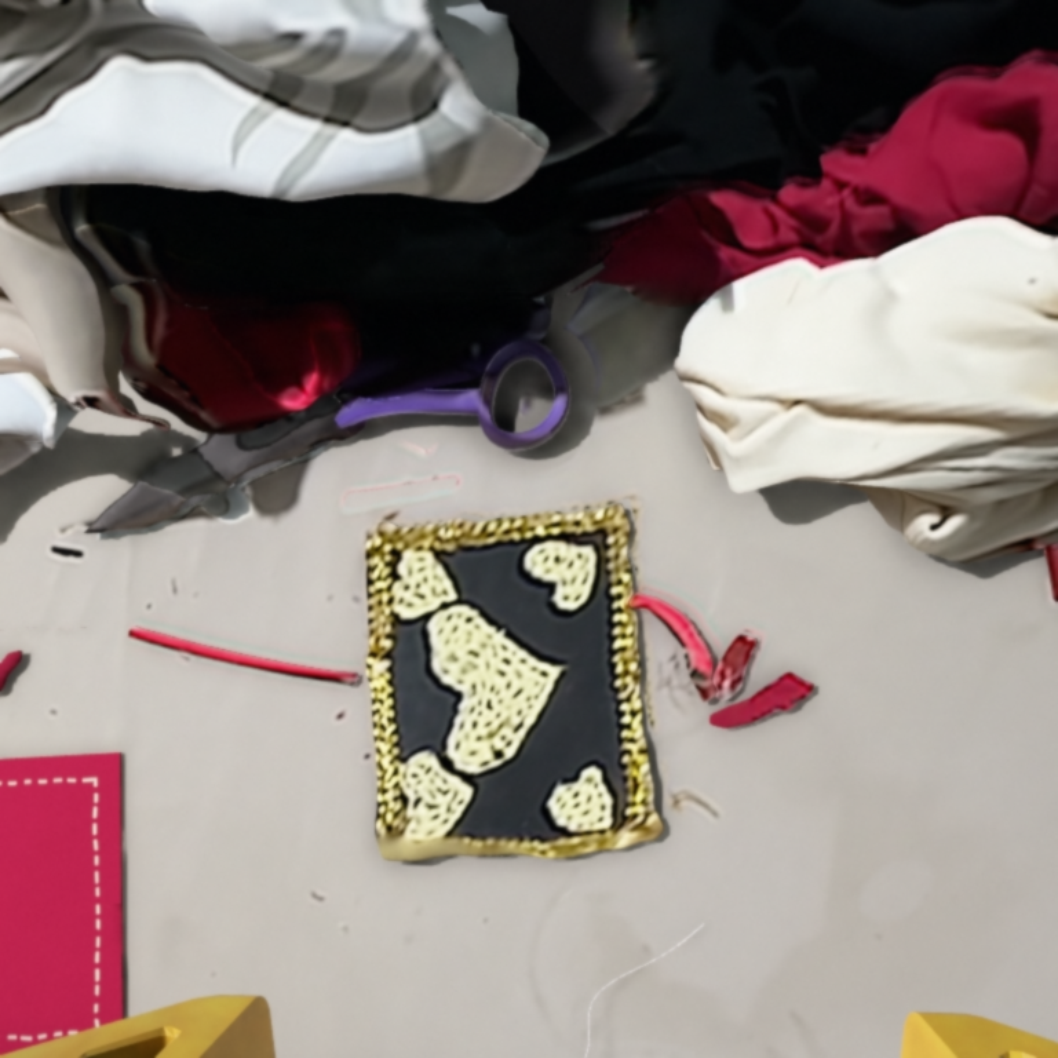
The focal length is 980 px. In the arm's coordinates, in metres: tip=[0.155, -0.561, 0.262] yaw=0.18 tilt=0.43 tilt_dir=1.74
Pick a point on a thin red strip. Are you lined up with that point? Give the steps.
Thin red strip: at (346, 677)
Where the gripper would land: (581, 741)
Offset right in the image ~ -0.086 m
Offset up in the image ~ 0.023 m
Image right, in the arm's axes = (cos(yaw), sin(yaw)) = (cos(0.18), sin(0.18)) = (0.984, 0.179)
Image up, in the arm's axes = (-sin(yaw), cos(yaw)) = (-0.179, 0.984)
Move = offset right * image right + offset up * image up = -0.086 * (0.984, 0.179) + 0.023 * (-0.179, 0.984) = (-0.089, 0.007) m
Goal = tip + move = (0.155, -0.561) + (-0.089, 0.007) = (0.066, -0.554) m
Distance to move = sqrt((-0.089)**2 + 0.007**2) = 0.089 m
Lined up (within 0.02 m)? 0.089 >= 0.02, so no
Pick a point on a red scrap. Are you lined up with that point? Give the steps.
Red scrap: at (792, 688)
Where the gripper would land: (581, 741)
Offset right in the image ~ 0.077 m
Offset up in the image ~ 0.019 m
Image right, in the arm's axes = (cos(yaw), sin(yaw)) = (cos(0.18), sin(0.18)) = (0.984, 0.179)
Image up, in the arm's axes = (-sin(yaw), cos(yaw)) = (-0.179, 0.984)
Move = offset right * image right + offset up * image up = 0.077 * (0.984, 0.179) + 0.019 * (-0.179, 0.984) = (0.072, 0.032) m
Goal = tip + move = (0.155, -0.561) + (0.072, 0.032) = (0.227, -0.529) m
Distance to move = sqrt(0.072**2 + 0.032**2) = 0.079 m
Lined up (within 0.02 m)? 0.079 >= 0.02, so no
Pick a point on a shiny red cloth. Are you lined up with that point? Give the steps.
Shiny red cloth: at (299, 351)
Where the gripper would land: (581, 741)
Offset right in the image ~ -0.099 m
Offset up in the image ~ 0.139 m
Image right, in the arm's axes = (cos(yaw), sin(yaw)) = (cos(0.18), sin(0.18)) = (0.984, 0.179)
Image up, in the arm's axes = (-sin(yaw), cos(yaw)) = (-0.179, 0.984)
Move = offset right * image right + offset up * image up = -0.099 * (0.984, 0.179) + 0.139 * (-0.179, 0.984) = (-0.122, 0.119) m
Goal = tip + move = (0.155, -0.561) + (-0.122, 0.119) = (0.033, -0.442) m
Distance to move = sqrt((-0.122)**2 + 0.119**2) = 0.170 m
Lined up (within 0.02 m)? 0.170 >= 0.02, so no
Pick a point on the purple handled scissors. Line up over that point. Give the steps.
Purple handled scissors: at (181, 473)
Where the gripper would land: (581, 741)
Offset right in the image ~ -0.151 m
Offset up in the image ~ 0.100 m
Image right, in the arm's axes = (cos(yaw), sin(yaw)) = (cos(0.18), sin(0.18)) = (0.984, 0.179)
Image up, in the arm's axes = (-sin(yaw), cos(yaw)) = (-0.179, 0.984)
Move = offset right * image right + offset up * image up = -0.151 * (0.984, 0.179) + 0.100 * (-0.179, 0.984) = (-0.166, 0.071) m
Goal = tip + move = (0.155, -0.561) + (-0.166, 0.071) = (-0.011, -0.490) m
Distance to move = sqrt((-0.166)**2 + 0.071**2) = 0.181 m
Lined up to begin with (within 0.02 m)? 0.181 >= 0.02, so no
